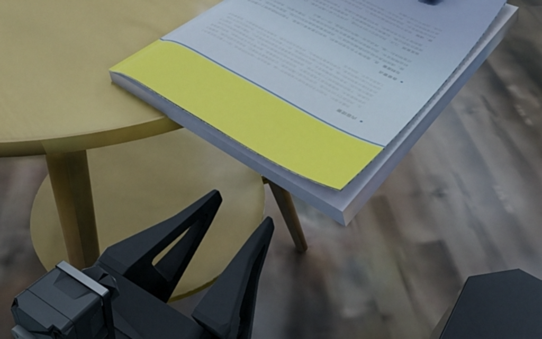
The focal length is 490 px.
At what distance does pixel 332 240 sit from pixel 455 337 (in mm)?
430

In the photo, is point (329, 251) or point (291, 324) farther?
point (329, 251)

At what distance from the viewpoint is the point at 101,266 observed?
0.832ft

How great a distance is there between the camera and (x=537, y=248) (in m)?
1.117

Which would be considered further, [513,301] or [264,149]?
[513,301]

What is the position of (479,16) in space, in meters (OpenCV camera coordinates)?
(0.160, -0.118, 0.374)

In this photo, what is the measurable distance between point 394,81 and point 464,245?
2.947 feet

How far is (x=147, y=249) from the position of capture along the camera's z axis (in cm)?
26.1

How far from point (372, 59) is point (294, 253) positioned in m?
0.791

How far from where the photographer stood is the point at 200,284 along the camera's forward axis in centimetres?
72.1

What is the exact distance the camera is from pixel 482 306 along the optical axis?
746mm

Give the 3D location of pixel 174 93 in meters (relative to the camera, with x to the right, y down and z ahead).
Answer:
(-0.060, -0.047, 0.305)

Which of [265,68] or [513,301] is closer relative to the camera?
[265,68]

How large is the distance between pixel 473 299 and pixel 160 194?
1.739 feet

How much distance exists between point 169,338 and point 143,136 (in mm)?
138

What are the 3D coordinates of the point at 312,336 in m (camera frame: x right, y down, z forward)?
(0.081, 0.330, 0.963)

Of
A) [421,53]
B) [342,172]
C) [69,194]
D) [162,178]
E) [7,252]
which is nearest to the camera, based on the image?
[342,172]

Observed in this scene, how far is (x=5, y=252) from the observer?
3.492ft

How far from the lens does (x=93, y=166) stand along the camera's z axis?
86.8 cm

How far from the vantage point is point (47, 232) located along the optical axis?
2.542 ft

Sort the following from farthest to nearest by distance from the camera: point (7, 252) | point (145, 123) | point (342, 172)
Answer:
point (7, 252)
point (145, 123)
point (342, 172)

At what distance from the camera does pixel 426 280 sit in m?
1.054

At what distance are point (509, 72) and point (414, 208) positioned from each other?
68.5 centimetres
